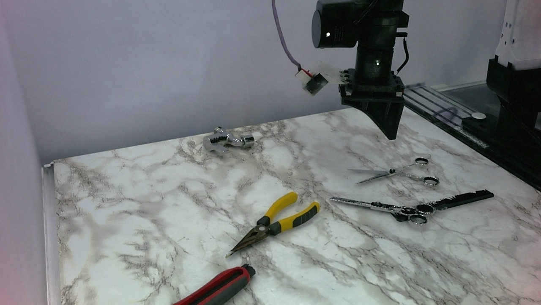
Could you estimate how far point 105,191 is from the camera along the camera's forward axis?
833 mm

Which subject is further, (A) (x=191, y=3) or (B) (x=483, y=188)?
(A) (x=191, y=3)

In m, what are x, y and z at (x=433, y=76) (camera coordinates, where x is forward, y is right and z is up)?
(1.230, 0.381, 0.177)

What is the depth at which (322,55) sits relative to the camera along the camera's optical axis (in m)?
1.090

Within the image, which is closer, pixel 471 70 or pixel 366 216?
pixel 366 216

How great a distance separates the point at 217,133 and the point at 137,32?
226 millimetres

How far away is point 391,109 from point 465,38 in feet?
1.598

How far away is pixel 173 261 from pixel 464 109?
28.40 inches

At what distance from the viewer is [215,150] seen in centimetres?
95.2

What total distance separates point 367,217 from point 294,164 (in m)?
0.186

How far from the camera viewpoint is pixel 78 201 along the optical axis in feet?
2.658

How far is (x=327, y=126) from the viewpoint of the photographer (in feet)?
3.393

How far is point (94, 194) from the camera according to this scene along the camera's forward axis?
2.713ft

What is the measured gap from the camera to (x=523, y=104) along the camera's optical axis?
0.867m

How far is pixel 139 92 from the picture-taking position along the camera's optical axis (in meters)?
0.972

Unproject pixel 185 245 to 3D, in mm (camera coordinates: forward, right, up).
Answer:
(712, -116, -125)

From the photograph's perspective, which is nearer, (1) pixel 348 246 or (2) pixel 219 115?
(1) pixel 348 246
